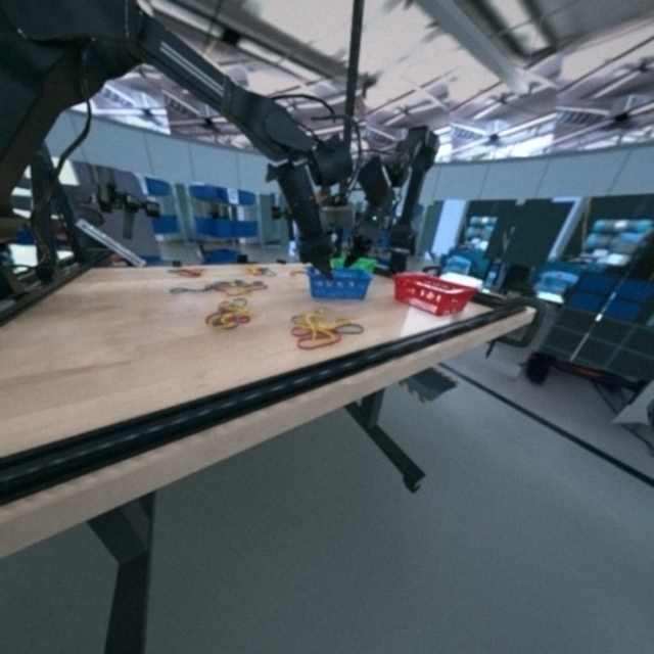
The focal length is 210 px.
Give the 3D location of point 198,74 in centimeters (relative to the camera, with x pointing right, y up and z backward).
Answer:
(-16.7, 33.0, -27.9)

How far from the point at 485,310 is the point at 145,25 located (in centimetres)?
72.5

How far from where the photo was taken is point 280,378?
20.9 centimetres

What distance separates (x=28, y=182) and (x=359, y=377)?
1133 mm

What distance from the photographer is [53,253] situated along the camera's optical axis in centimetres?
44.7

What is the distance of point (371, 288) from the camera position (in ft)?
2.07

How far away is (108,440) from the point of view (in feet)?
0.46

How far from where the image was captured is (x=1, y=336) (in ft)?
0.90

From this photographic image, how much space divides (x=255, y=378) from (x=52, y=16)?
428mm

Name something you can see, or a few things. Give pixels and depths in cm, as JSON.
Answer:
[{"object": "blue basket", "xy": [359, 290], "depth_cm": 49.8}, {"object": "red basket", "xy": [441, 307], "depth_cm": 42.9}]

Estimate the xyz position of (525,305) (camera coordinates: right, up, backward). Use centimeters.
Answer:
(42.2, 4.7, -45.5)

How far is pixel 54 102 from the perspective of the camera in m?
0.27

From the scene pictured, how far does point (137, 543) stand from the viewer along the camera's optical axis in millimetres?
609

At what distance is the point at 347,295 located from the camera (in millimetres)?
504

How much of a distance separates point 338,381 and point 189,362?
177 mm

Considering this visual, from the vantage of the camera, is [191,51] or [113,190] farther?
[113,190]

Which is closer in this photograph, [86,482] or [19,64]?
[86,482]

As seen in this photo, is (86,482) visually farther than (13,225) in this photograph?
No
